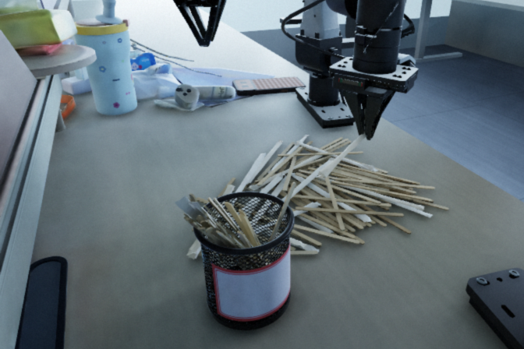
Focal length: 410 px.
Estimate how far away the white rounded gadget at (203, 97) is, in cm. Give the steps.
Real span ≈ 12.2 cm
Endpoints: (174, 96), (232, 98)
Span in pixels = √((232 − 174)² + (98 − 96)²) = 58 px
Depth = focal length × real span / span in pixels = 410 × 12.2 / 58 = 86.2 cm
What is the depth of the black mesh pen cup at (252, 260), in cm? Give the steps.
Real span ≈ 7.8 cm
Endpoints: (202, 260), (289, 260)
Span in pixels = 289 − 202 = 87 px
Depth = focal length × real span / span in pixels = 410 × 7.8 / 87 = 36.8 cm
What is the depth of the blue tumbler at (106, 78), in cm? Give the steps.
Real span ≈ 15.9 cm
Endpoints: (102, 35), (110, 115)
Span in pixels = √((110 − 102)² + (115 − 35)²) = 80 px
Depth = focal length × real span / span in pixels = 410 × 15.9 / 80 = 81.5 cm
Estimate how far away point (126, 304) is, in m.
0.400
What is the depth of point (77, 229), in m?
0.504
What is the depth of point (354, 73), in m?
0.514
